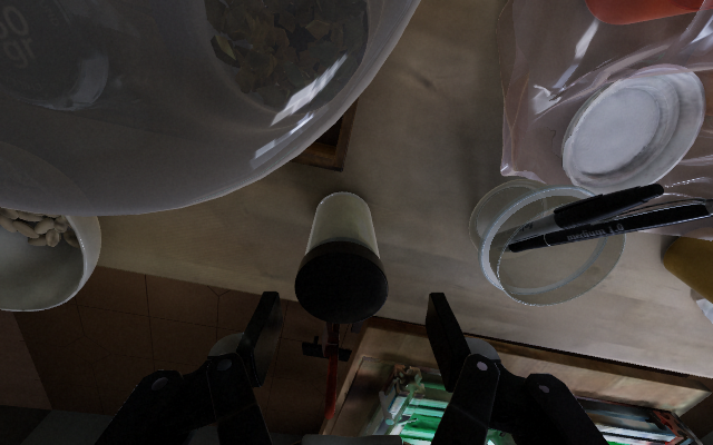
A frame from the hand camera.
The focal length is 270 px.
Before approaching the surface at [595, 186], the arm must first move 8.0 inches to the right and 1.1 inches up.
Measured from the fingertips in the gripper frame, the surface at [384, 189] lies 1.0 inches to the right, 0.9 inches up and 4.2 inches forward.
Along the gripper's pointing direction, the surface at [633, 284] lies ahead of the fingertips by 4.5 inches.
